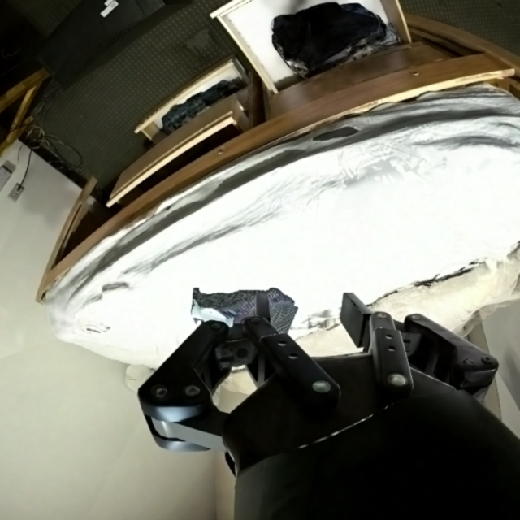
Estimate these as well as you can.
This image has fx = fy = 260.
[request] For a straight-on approach to the spot at (273, 160), what lateral and vertical repositioning does the gripper need first in inches?
[reply] 0.1 to the left, 5.4 up
[request] To have my jaws aim straight at the spot at (375, 233), which way in my camera view: up or down?
[reply] up
[request] Which way is the spot at (376, 266), left or right of the gripper jaws?
[reply] right
